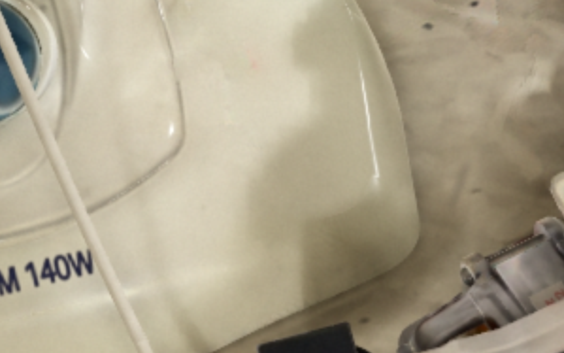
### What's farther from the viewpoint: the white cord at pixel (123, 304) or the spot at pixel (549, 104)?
the spot at pixel (549, 104)

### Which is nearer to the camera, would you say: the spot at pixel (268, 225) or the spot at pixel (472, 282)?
the spot at pixel (472, 282)

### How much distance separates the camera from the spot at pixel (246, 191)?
~54.9 cm

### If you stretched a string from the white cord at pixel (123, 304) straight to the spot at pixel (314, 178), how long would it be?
~9.9 cm

